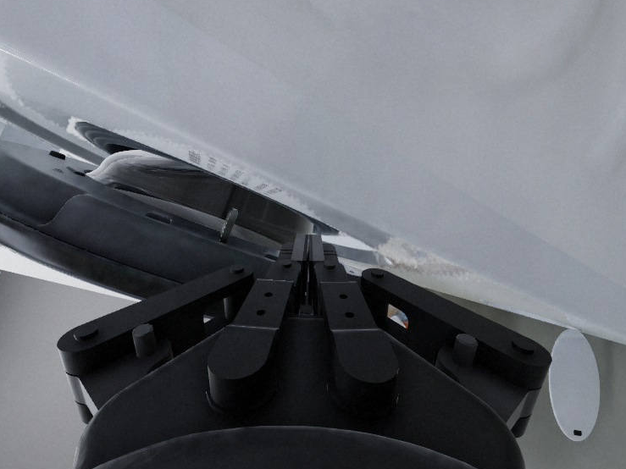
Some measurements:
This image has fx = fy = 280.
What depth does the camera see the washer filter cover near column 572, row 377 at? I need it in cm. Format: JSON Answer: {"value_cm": 29.9}
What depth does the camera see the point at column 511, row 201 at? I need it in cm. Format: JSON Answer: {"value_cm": 18.3}
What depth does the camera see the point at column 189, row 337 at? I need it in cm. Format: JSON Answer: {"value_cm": 9.1}
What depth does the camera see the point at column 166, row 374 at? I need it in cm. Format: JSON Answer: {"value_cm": 6.3}
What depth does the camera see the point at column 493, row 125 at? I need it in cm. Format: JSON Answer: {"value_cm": 17.4}
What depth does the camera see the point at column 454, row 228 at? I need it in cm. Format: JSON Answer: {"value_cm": 16.4}
